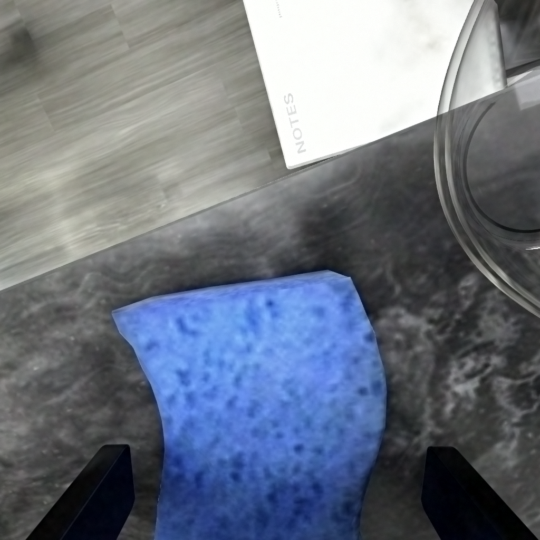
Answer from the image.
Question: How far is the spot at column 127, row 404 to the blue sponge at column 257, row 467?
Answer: 6.3 centimeters.

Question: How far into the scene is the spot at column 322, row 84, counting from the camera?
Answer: 17.4 centimeters.

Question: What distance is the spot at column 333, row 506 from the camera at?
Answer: 6.1 centimeters.

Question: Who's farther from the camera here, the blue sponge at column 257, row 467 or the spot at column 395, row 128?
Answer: The spot at column 395, row 128.

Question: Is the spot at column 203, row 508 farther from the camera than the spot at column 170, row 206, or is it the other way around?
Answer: The spot at column 170, row 206.

